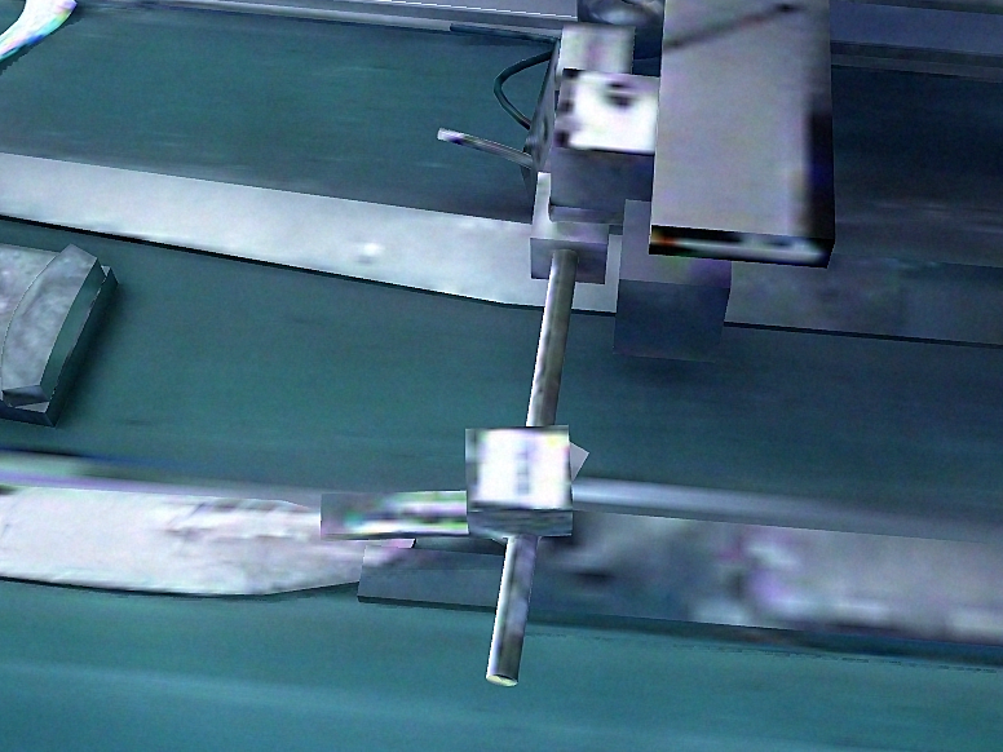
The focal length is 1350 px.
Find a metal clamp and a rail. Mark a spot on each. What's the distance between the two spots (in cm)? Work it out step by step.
Metal clamp: at (517, 511), depth: about 21.8 cm
Rail: at (895, 582), depth: about 26.4 cm
Gap in the image plane: about 7.4 cm
Depth gap = 26.4 - 21.8 = 4.6 cm
Total distance = sqrt(gap in the image plane^2 + depth gap^2) = sqrt(7.4^2 + 4.6^2) = 8.7 cm
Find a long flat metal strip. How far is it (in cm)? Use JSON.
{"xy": [290, 225], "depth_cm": 31.9}
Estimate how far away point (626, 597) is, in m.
0.260
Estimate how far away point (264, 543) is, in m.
0.274
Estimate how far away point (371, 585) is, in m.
0.269
